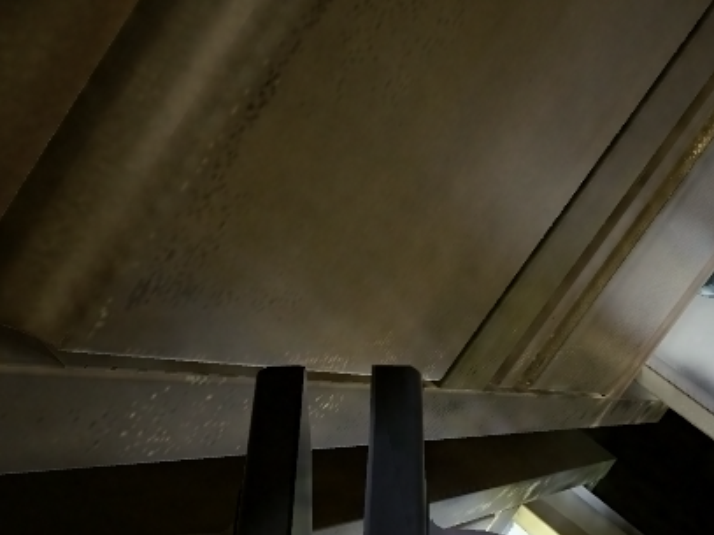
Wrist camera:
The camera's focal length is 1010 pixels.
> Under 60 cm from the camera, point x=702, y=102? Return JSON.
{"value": true}
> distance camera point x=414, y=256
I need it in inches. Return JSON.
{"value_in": 8.6}
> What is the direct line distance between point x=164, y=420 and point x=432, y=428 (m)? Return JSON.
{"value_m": 0.147}
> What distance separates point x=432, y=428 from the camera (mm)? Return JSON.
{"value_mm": 312}
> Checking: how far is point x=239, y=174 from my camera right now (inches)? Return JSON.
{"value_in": 5.9}
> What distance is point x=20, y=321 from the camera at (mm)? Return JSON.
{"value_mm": 140}
